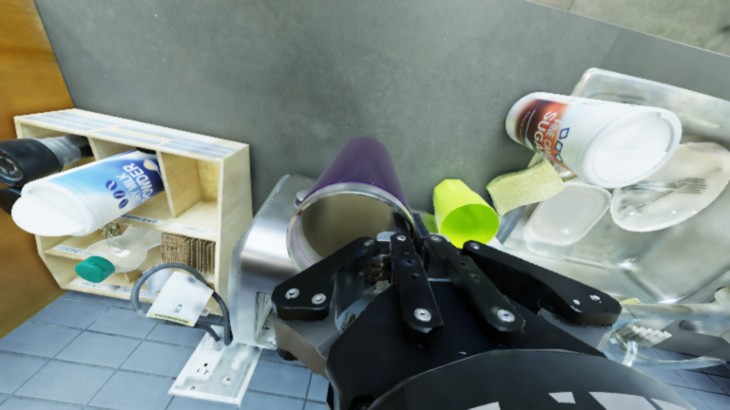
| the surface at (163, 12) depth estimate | 33.8 cm |
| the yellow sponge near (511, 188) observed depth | 42.3 cm |
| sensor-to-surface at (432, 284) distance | 9.7 cm |
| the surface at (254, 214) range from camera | 50.4 cm |
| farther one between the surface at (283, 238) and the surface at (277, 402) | the surface at (277, 402) |
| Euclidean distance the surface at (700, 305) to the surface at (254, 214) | 78.7 cm |
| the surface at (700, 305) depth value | 37.5 cm |
